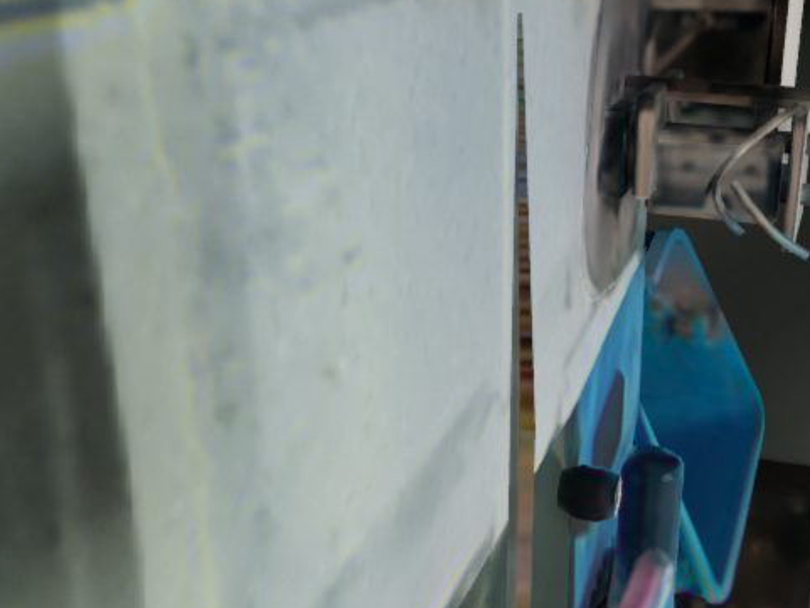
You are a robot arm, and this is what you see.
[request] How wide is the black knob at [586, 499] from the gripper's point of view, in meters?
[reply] 0.053 m.
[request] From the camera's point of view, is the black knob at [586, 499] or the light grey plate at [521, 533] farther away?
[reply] The black knob.
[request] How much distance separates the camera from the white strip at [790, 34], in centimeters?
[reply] 103.4 cm.
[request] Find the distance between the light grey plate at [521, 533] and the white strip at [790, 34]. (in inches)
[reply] 39.8 in.
